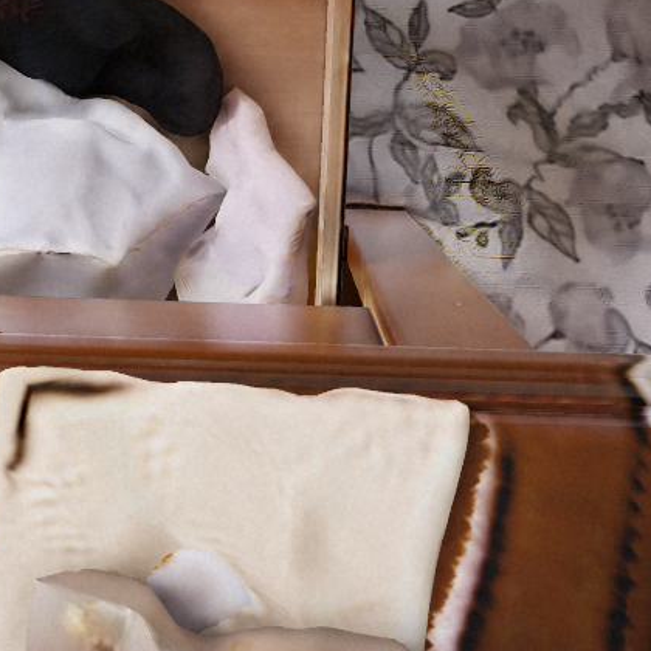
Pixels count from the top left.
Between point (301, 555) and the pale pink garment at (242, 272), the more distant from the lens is the pale pink garment at (242, 272).
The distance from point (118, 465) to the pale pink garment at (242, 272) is 28 centimetres.
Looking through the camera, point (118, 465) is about 24 centimetres away.
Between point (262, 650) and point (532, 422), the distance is 8 centimetres.
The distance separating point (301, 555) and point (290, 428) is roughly 3 centimetres.
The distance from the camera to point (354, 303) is 65 centimetres.
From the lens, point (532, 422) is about 25 centimetres away.
